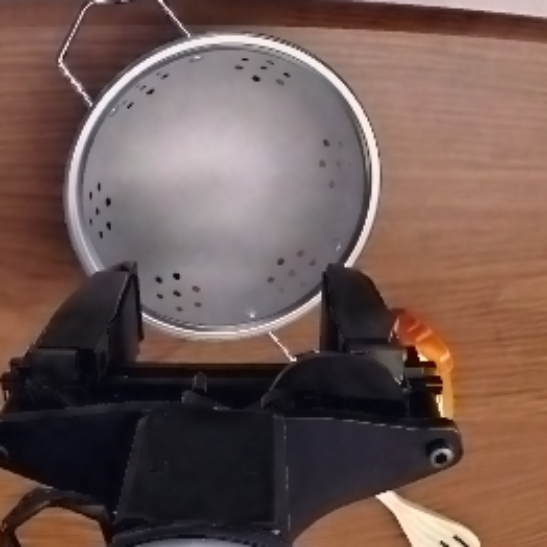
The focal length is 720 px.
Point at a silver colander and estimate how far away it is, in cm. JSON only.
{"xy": [251, 199], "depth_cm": 24.5}
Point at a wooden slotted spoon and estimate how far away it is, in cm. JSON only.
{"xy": [424, 522], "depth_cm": 33.0}
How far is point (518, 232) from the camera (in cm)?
28.9
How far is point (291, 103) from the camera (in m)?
0.23
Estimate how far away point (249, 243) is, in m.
0.25
